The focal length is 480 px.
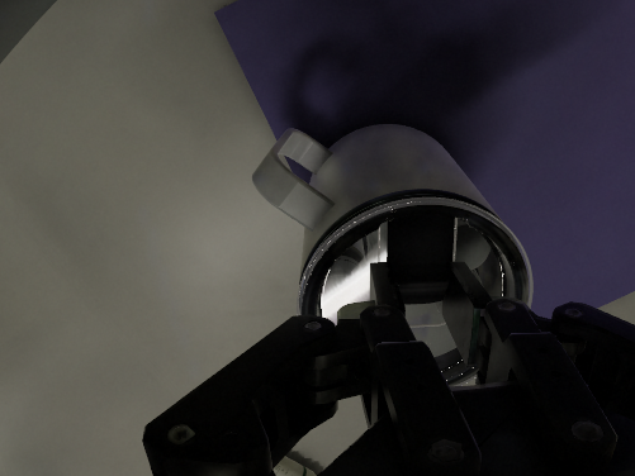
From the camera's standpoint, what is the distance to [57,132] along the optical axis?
248 mm

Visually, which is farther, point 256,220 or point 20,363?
point 20,363

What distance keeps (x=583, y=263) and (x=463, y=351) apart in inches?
7.25

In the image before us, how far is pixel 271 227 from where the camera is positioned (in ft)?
0.90

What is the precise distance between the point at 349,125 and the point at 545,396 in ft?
0.61

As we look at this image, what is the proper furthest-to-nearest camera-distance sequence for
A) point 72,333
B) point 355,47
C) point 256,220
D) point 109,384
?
point 109,384
point 72,333
point 256,220
point 355,47

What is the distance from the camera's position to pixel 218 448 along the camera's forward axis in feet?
0.25

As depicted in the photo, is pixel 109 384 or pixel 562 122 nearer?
pixel 562 122

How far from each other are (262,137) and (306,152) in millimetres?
33

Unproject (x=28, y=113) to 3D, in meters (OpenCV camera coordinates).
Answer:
(-0.170, -0.073, 0.243)

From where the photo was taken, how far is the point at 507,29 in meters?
0.22

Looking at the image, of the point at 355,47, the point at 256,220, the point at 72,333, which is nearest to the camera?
the point at 355,47

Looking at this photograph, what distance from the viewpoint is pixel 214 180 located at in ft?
0.86

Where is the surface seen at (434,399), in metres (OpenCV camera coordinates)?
(0.021, 0.029, 0.083)

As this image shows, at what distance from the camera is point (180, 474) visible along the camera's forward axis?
77 mm

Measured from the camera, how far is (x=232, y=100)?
0.24m

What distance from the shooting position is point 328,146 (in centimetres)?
24.8

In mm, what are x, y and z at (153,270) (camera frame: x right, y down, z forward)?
(-101, 20, 288)

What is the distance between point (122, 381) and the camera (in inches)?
13.07

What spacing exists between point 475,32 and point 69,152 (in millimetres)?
233

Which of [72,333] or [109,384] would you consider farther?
[109,384]

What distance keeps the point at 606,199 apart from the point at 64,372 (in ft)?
1.31

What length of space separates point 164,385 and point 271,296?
11.7 cm
